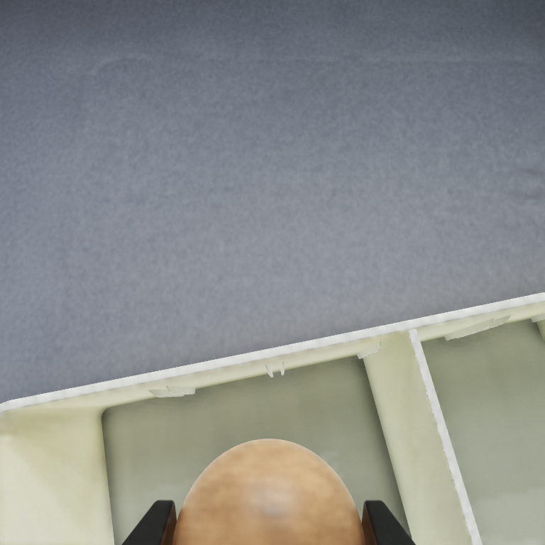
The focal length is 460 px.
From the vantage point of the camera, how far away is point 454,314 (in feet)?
0.363

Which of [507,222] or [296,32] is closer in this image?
[507,222]

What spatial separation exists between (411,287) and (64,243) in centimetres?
14.5

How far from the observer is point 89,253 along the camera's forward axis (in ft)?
0.622

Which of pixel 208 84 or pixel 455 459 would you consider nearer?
pixel 455 459

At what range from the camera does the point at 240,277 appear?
18.6cm

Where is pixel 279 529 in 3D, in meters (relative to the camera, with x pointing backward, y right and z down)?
(-0.082, 0.001, 0.046)

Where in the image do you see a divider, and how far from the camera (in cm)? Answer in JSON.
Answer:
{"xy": [398, 370], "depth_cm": 12.8}

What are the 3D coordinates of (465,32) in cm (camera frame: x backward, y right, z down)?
(-21.3, 9.1, -11.3)

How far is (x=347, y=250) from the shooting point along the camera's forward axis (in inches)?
7.40

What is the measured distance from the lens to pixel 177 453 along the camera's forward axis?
167 millimetres

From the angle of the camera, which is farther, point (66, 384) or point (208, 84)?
point (208, 84)

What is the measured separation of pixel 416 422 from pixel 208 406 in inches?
3.19

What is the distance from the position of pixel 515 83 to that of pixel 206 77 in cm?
14.0

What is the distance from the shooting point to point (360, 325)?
18.0cm

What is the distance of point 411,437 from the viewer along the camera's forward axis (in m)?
0.130

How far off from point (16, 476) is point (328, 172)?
15.4 centimetres

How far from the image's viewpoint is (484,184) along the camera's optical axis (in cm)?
19.4
